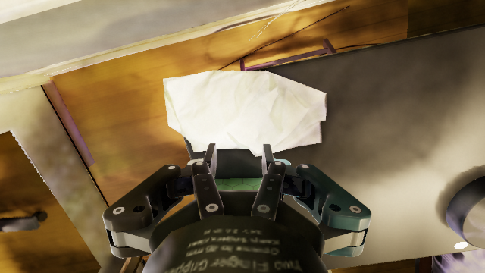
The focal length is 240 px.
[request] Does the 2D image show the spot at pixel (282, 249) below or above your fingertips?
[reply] below
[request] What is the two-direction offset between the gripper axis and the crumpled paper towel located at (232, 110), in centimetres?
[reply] 1.0 cm left and 1.7 cm up
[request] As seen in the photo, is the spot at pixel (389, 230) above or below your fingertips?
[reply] below
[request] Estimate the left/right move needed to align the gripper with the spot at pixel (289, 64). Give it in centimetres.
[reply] 6.0 cm right
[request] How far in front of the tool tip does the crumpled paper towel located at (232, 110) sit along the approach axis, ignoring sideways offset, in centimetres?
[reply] about 8.9 cm
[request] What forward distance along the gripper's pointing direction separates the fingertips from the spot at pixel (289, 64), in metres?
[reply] about 0.103 m
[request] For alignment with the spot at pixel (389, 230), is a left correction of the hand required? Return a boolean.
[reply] false
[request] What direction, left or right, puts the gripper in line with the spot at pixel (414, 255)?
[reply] right
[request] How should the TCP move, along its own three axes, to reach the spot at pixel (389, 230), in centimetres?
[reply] 24.2 cm right, 18.9 cm down and 10.6 cm forward
